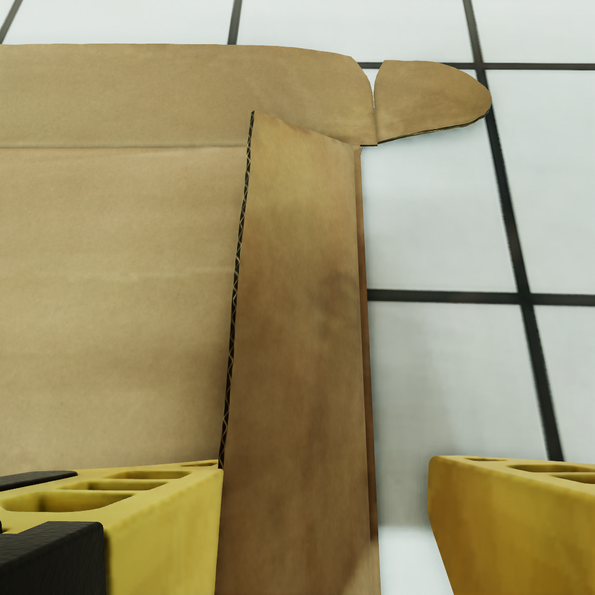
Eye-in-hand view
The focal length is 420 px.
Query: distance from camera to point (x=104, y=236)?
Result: 134 mm
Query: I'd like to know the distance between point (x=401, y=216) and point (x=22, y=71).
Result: 156 mm
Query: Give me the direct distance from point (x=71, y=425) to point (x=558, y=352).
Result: 135 mm
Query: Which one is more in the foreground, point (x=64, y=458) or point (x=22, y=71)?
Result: Point (x=64, y=458)
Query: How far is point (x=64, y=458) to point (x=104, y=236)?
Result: 67 mm
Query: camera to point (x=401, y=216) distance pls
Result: 137 mm
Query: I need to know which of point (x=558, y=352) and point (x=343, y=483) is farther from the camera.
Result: Point (x=558, y=352)
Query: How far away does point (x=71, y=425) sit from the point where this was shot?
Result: 111 mm
